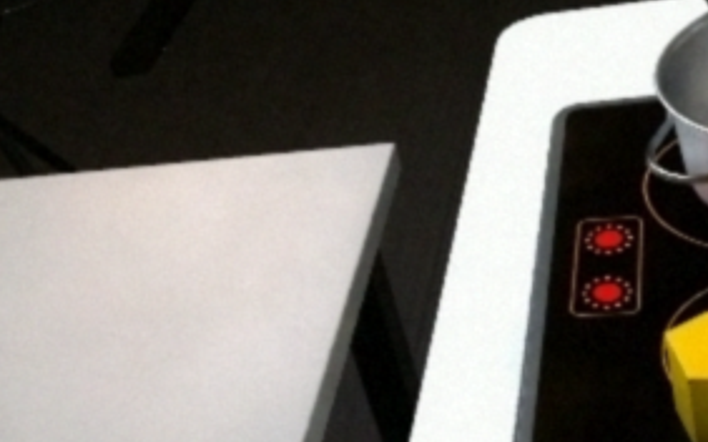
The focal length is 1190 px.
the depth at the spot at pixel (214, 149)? About 72.3 in
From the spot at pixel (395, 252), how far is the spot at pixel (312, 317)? About 29.7 in
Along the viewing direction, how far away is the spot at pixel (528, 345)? About 20.4 in
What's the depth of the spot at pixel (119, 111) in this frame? About 79.6 in
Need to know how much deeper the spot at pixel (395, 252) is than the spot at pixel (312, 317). About 29.6 in
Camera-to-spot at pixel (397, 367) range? About 38.1 in
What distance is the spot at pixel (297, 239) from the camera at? About 33.1 in
